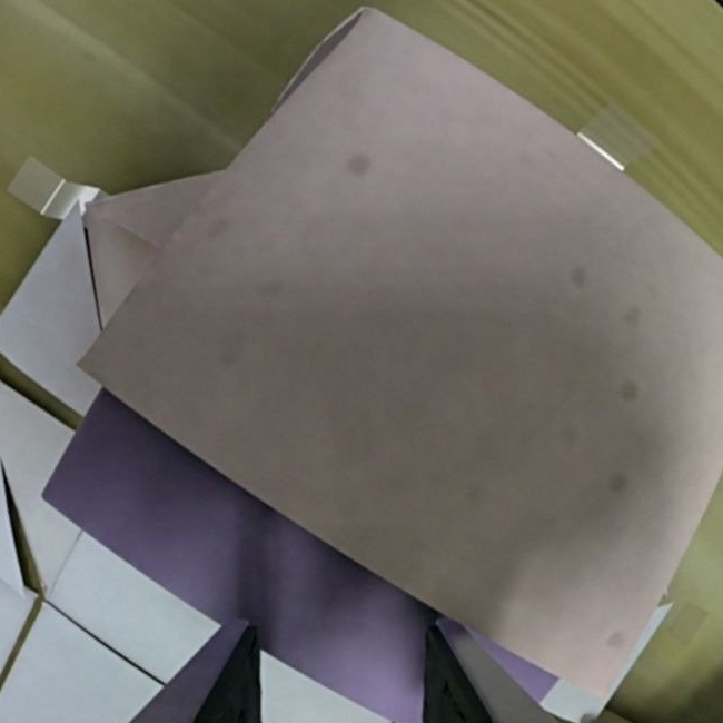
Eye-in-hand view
Do you think pixel column 683, row 384 or pixel column 214, row 161 is closer to the camera?
[A] pixel column 214, row 161
[B] pixel column 683, row 384
B
how far is it pixel column 298, row 286 to pixel column 683, row 384
[A] 0.141 metres
[B] 0.080 metres
B
Tell me if pixel column 298, row 286 is beyond 0.076 metres from the camera.
[A] Yes
[B] No
A
how far away is pixel column 227, row 314 from the camera in this shot
[A] 0.170 metres
[B] 0.097 metres
[C] 0.296 metres
[D] 0.516 metres
B
How far does pixel column 712, row 469 lie from the point of view of this shot?
[A] 0.223 metres
[B] 0.052 metres
[C] 0.461 metres
[D] 0.108 metres
D
For the log: distance between pixel column 227, row 314 and pixel column 125, row 436?
[A] 0.036 metres
[B] 0.058 metres
A
